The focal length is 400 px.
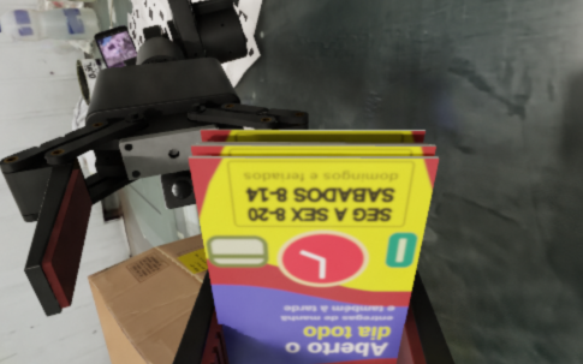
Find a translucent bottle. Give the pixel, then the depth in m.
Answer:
(29, 21), 0.983 m

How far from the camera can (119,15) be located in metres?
0.939

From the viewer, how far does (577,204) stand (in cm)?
28.6

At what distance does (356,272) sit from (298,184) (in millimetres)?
29

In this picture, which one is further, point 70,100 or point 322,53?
point 70,100

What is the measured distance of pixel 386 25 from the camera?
0.371 m

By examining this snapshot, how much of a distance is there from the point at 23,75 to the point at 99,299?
2.680 feet

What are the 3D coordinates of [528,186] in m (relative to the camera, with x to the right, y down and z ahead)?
(0.189, 0.004, 0.310)

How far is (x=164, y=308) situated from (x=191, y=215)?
0.337 metres

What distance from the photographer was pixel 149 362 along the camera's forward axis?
1.614 feet

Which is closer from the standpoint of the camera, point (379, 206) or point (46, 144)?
point (379, 206)

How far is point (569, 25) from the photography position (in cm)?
25.8

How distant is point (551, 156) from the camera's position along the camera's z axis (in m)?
0.290

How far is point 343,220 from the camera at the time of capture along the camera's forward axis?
8.8cm

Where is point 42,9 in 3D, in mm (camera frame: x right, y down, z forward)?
(-689, -482, 1113)

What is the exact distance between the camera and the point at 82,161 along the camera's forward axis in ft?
3.763

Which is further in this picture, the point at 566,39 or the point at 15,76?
the point at 15,76

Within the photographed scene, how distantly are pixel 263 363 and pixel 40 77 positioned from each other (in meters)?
1.377
